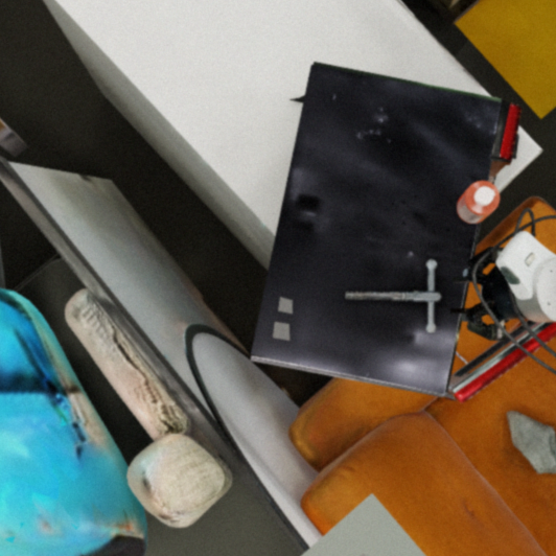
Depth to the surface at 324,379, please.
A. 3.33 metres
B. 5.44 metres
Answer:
A
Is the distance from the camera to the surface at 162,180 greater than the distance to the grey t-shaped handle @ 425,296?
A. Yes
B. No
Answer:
A
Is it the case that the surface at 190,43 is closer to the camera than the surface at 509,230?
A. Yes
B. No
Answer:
A
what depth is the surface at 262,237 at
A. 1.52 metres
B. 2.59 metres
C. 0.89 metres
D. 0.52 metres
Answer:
B
